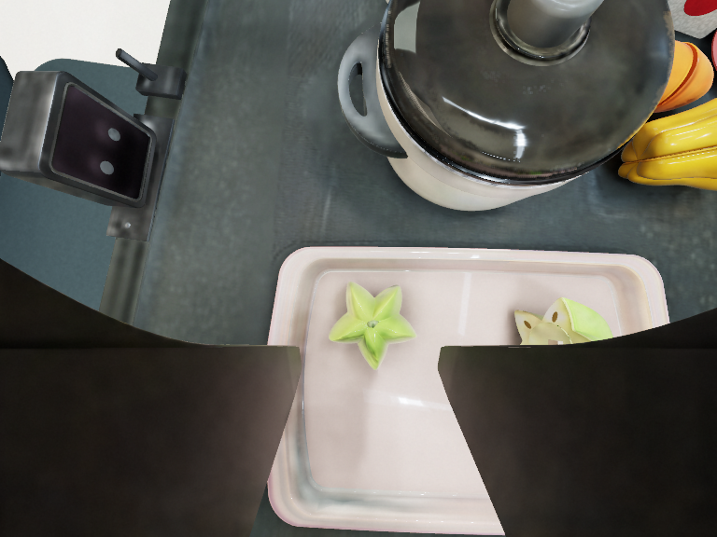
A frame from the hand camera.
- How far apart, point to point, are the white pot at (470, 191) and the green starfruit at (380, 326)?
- Roughly 74 mm in a straight line.
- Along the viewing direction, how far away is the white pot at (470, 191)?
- I'd say 115 mm.
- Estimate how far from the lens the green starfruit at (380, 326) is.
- Around 124 mm.
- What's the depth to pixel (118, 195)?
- Close to 139 mm.
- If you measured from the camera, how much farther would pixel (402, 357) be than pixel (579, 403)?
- About 111 mm.
